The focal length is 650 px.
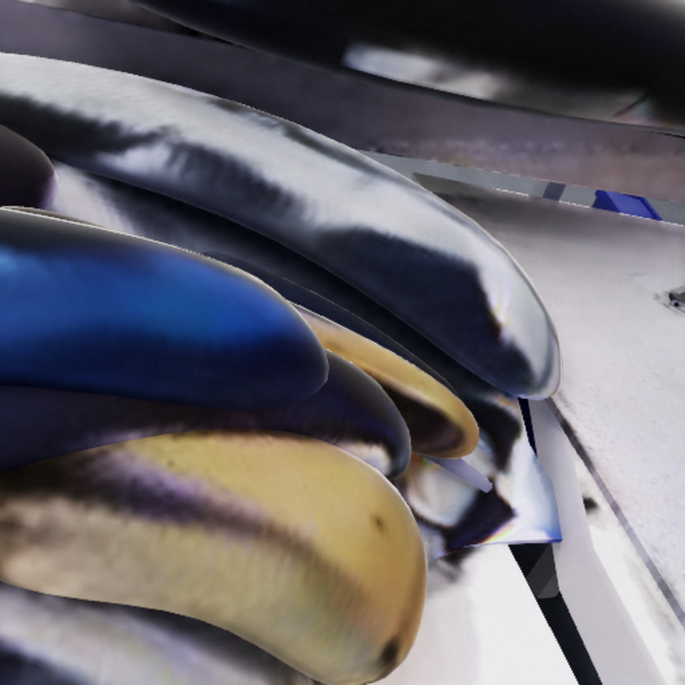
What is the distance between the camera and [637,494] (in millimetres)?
366

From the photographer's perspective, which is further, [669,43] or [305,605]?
[669,43]

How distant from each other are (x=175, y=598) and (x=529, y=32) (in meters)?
0.403

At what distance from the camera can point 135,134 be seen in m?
0.391

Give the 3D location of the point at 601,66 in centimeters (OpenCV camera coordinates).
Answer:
(18.8, -20.0, 47.5)

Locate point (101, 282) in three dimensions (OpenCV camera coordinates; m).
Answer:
(-0.086, -0.021, 0.234)

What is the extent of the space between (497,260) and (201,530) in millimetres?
278

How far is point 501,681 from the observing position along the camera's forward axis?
0.292 m

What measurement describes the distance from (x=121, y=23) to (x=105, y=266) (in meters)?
0.367

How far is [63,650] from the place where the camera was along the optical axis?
209mm

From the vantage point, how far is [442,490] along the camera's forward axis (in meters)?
0.359

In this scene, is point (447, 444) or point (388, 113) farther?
point (388, 113)

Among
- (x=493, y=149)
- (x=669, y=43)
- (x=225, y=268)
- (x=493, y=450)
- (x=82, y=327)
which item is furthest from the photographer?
(x=493, y=149)

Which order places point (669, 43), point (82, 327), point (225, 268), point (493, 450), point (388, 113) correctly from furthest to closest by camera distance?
point (388, 113) > point (669, 43) > point (493, 450) > point (225, 268) > point (82, 327)

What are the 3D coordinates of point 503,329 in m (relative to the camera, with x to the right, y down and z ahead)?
(0.096, -0.008, 0.390)

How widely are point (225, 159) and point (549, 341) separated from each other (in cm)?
23.5

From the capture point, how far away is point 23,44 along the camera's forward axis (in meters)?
0.512

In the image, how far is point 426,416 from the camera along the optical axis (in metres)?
0.329

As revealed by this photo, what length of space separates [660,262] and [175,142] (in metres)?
0.509

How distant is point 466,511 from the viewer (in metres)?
0.357

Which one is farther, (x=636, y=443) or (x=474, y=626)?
(x=636, y=443)

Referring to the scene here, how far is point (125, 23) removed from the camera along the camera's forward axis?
0.519 m

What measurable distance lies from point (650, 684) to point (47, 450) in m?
0.268
